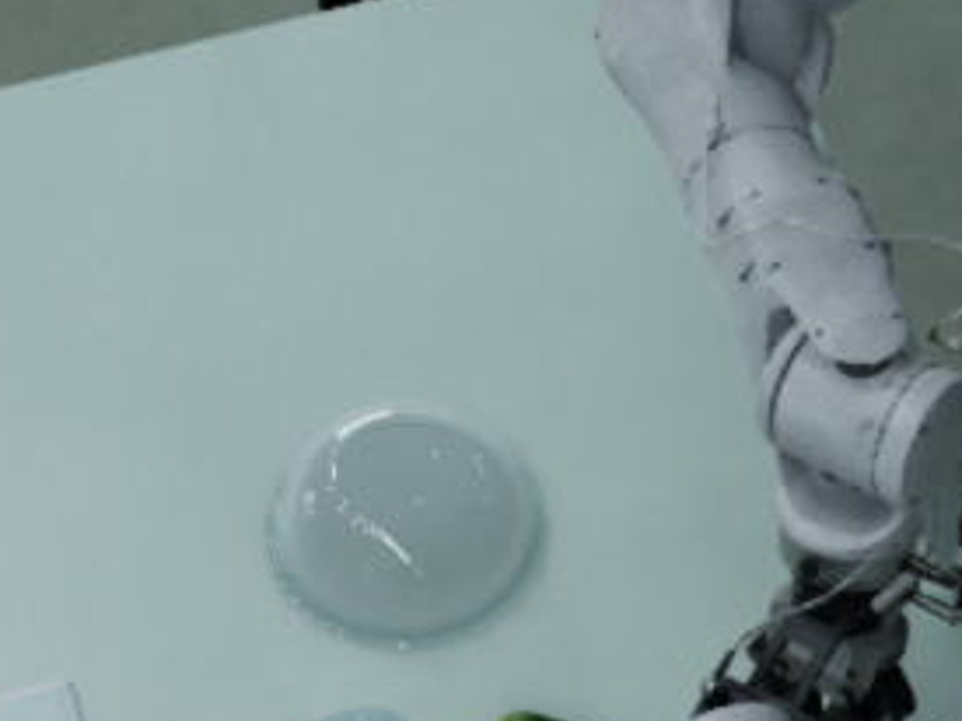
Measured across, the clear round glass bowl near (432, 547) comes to 0.5 feet.
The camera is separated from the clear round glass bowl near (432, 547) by 8.2 feet.
